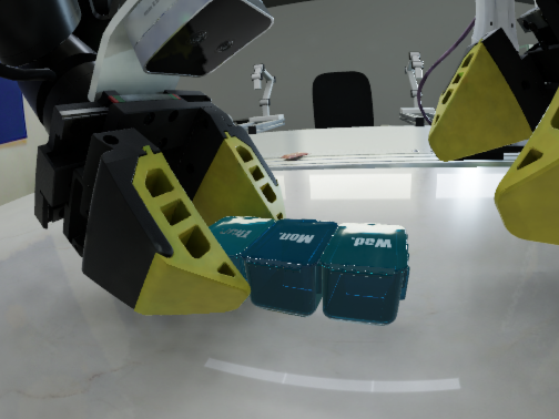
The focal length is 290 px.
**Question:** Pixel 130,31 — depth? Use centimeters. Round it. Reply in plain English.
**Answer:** The depth at pixel 130,31 is 8 cm.

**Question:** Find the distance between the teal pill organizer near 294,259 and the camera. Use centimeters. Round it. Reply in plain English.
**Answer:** From the viewpoint of this photo, the teal pill organizer near 294,259 is 10 cm away.

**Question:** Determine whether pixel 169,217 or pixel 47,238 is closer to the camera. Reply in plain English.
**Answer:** In this photo, of pixel 169,217 and pixel 47,238, the one closer to the camera is pixel 169,217.

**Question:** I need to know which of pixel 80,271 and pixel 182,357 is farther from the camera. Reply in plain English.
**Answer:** Between pixel 80,271 and pixel 182,357, the object deeper in the scene is pixel 80,271.

